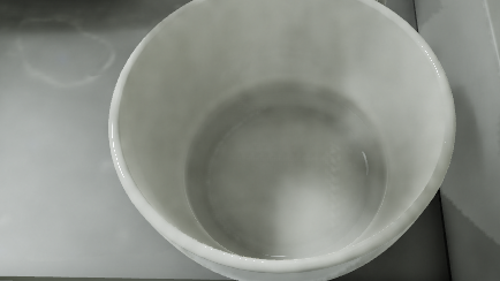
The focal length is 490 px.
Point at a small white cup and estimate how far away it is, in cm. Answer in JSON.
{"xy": [239, 156], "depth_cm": 18.9}
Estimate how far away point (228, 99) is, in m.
0.19
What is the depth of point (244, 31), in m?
0.18
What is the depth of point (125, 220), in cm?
18.3
